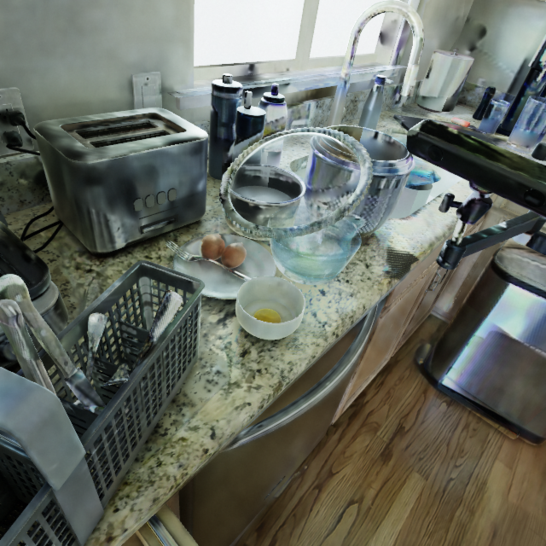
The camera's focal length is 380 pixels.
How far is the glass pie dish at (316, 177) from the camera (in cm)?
69.7
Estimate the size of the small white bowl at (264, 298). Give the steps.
Physical size ≈ 10.4 cm
Opposite edges: (236, 301), (303, 314)
Size in pixels = √((303 − 236)² + (314 − 301)²) = 68 px
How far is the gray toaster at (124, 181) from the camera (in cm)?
67.9
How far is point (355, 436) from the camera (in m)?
1.49
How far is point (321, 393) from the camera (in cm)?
66.4
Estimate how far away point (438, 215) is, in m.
1.02
